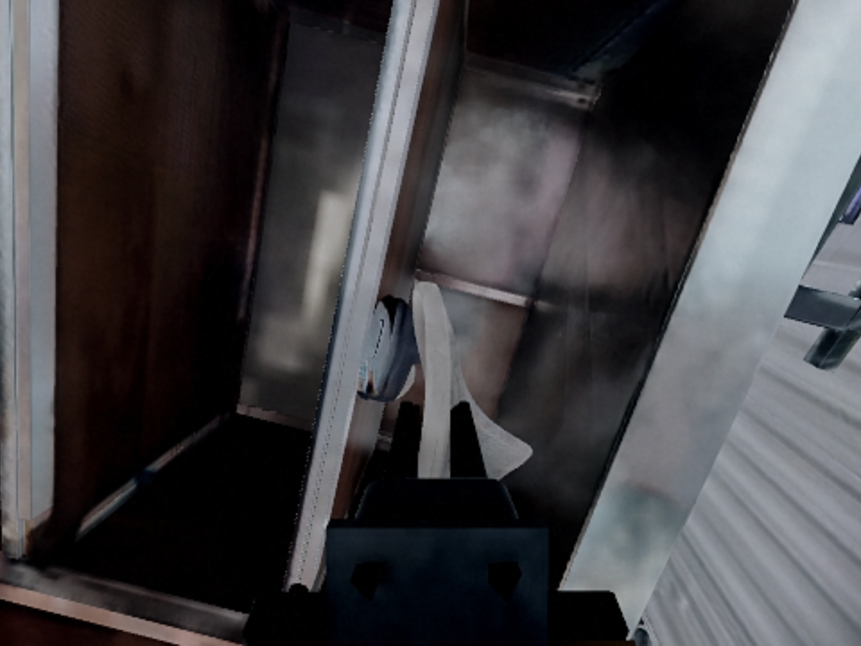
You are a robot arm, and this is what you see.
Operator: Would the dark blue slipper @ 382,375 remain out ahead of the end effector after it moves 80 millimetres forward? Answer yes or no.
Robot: yes
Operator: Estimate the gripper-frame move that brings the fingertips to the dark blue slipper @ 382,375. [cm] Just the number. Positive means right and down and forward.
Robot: -4.7, 9.6, 17.8
